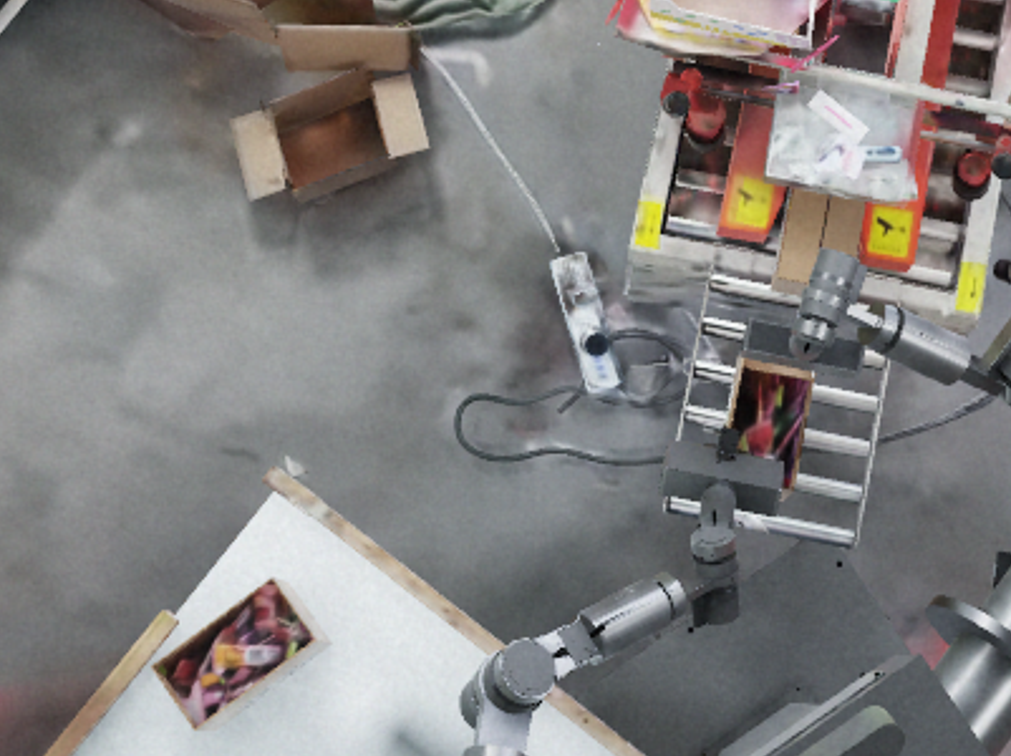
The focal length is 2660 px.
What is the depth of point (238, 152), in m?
4.412
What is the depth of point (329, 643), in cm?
367.0
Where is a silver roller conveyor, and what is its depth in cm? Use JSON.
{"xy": [845, 442], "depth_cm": 391.2}
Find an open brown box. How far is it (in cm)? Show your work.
Location: (356, 137)
Opposite edges: (229, 118), (418, 105)
Size in the image = √((418 - 229)² + (118 - 105)²) = 189 px
Real size ≈ 31.5 cm
Distance = focal length · real size / size in the image = 2660 · 31.5 / 189 = 443.3 cm
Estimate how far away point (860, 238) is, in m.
3.913
